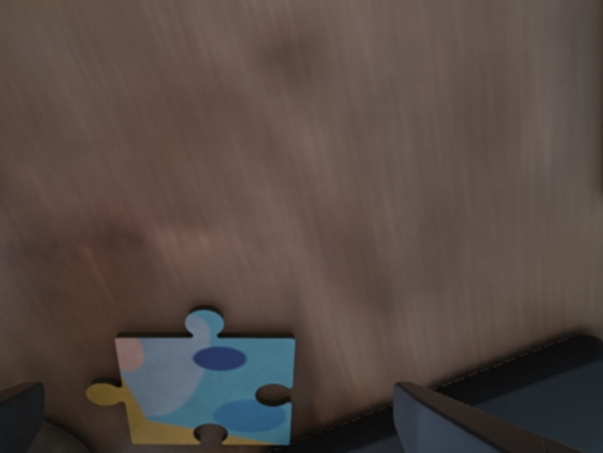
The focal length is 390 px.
- Compute the x-y correction (gripper frame, no approach) needed to point the gripper at point 343,166. Measure in millimeters. Number only. Positive means right and down.
= +33, -60
- Estimate how far point 122,302 sits to the left or right of the gripper tips. Measure in millimeters. Number only. Count right as positive.
= -33
- What is the distance that the fingertips are from point 267,307, in millimeters? Number only.
= 35
- Along the line the hand is pointing, how far ahead of the fingertips does point 343,166 lie, in millimeters? Number only.
= 9
- how much further forward from fingertips to point 122,302
Measure in millimeters. Number only.
= 26
- Up-down offset from the TCP line to point 122,302, per the wrist camera, in millimeters? Number only. Count down as positive.
= -18
